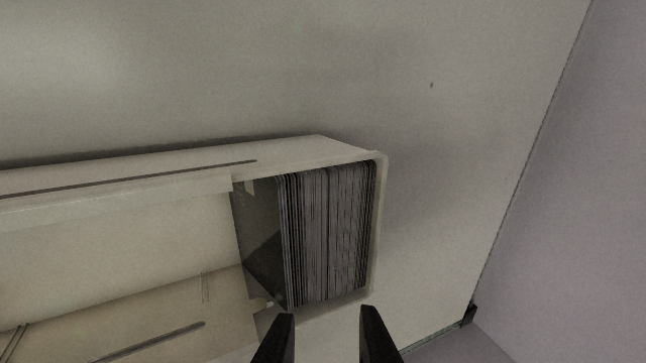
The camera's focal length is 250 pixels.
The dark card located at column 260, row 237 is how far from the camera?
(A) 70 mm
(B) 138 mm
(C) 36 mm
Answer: B
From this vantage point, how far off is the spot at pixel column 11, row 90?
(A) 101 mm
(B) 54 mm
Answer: A
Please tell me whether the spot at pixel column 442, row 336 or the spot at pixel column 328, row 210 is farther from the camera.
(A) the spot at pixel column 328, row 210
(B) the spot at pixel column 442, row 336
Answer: B
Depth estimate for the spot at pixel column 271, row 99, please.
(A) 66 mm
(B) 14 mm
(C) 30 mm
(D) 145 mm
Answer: D
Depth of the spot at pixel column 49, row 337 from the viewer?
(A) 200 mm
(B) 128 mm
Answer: B
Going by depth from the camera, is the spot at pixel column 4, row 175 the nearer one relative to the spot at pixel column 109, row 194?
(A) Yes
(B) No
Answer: B
